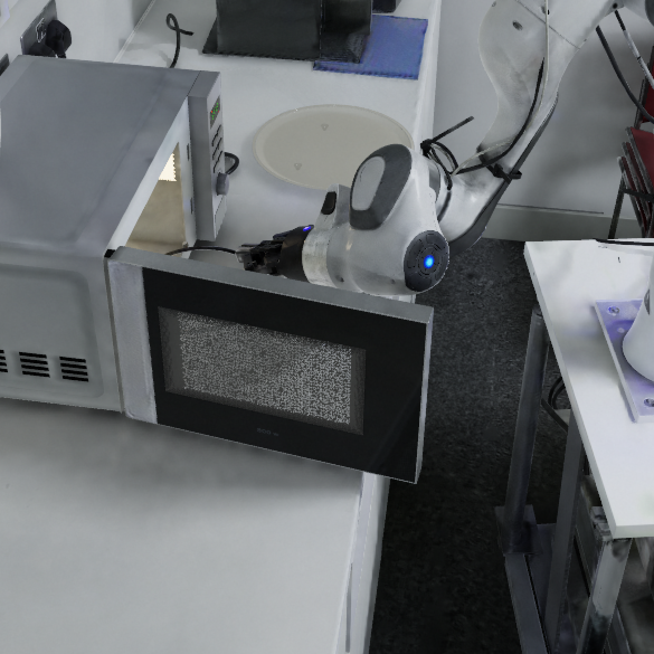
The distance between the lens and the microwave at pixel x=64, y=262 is 1.30m.
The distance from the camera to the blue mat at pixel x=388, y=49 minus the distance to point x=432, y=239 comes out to 0.87m.
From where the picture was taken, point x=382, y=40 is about 2.22m away.
